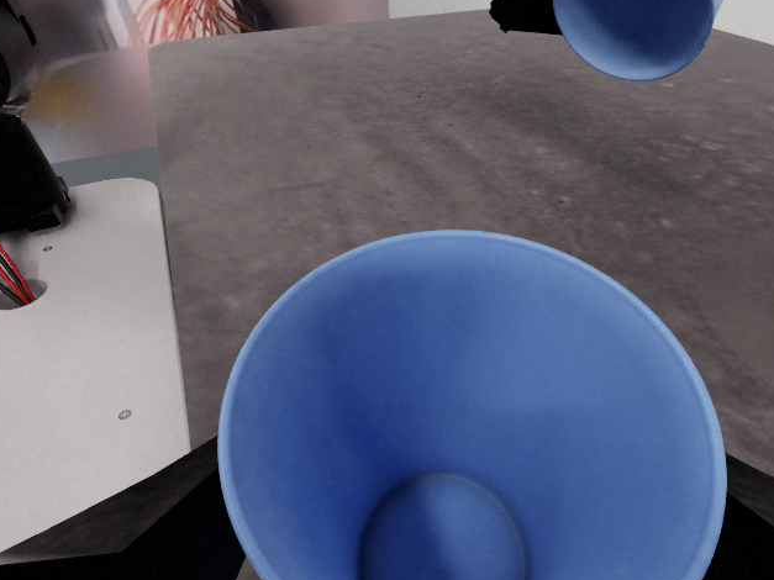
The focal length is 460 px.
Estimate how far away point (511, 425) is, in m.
0.15
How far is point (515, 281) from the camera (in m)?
0.12
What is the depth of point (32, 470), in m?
0.19
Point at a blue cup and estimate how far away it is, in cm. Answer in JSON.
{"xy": [401, 444], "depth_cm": 15.9}
